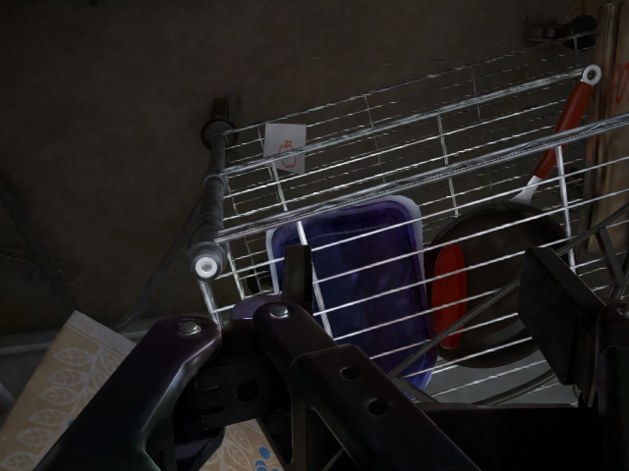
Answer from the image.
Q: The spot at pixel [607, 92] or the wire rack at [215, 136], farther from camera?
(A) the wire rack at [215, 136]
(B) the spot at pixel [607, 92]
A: A
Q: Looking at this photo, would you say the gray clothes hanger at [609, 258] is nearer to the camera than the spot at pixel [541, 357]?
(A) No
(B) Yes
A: B
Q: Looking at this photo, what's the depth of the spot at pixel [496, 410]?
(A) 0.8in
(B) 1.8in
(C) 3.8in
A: C
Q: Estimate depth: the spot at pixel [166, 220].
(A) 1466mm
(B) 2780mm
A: A
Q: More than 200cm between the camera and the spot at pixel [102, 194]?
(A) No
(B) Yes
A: A
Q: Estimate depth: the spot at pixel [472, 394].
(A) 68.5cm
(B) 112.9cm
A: B
